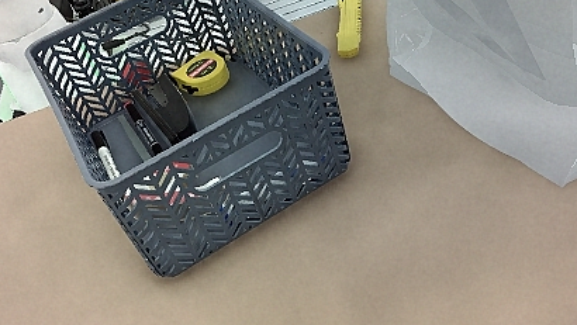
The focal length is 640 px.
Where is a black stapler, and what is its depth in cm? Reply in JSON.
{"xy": [179, 127], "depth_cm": 66.2}
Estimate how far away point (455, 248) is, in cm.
49.9
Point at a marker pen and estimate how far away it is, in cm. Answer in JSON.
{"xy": [109, 165], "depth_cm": 66.7}
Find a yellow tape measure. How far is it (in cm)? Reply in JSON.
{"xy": [216, 75], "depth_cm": 73.3}
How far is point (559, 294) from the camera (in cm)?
44.7
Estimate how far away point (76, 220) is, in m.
0.639
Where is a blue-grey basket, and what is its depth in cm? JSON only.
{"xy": [263, 114], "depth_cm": 50.7}
